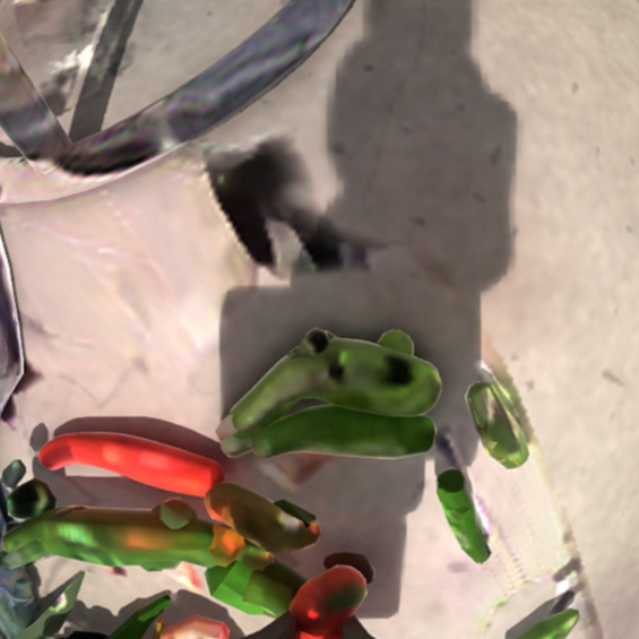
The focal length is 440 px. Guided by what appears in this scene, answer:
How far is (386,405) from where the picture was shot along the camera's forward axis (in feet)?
0.47

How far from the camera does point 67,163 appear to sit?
6.14 inches

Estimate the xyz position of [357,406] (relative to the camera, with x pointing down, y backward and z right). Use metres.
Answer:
(0.030, -0.148, 0.013)

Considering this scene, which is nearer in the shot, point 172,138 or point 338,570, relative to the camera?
point 338,570

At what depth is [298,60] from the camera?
163 mm

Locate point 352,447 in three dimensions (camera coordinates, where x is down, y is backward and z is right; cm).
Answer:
(4.5, -14.9, 1.1)

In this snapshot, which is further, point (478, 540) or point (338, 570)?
point (478, 540)

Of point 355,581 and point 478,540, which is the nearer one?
point 355,581

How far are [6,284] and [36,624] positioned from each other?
0.18m

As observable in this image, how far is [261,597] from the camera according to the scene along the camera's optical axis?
0.14 meters

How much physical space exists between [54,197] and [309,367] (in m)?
0.14

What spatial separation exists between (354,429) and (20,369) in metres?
0.16

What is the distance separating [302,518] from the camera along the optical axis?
15.5cm

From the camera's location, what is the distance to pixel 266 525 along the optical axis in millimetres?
148

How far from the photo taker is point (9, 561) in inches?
5.44

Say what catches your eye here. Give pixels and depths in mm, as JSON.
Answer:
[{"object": "loose green pepper", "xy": [337, 361], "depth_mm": 145}, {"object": "loose red pepper", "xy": [350, 571], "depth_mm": 122}]

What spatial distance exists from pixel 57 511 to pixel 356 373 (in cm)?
14.5

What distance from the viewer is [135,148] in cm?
15.6
